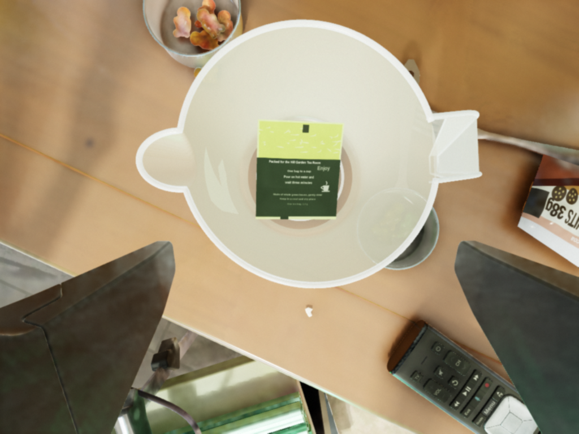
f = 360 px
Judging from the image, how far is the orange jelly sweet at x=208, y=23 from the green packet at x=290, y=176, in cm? 13.5 cm
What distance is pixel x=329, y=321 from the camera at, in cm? 30.3 cm
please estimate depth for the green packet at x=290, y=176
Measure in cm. 27.6 cm
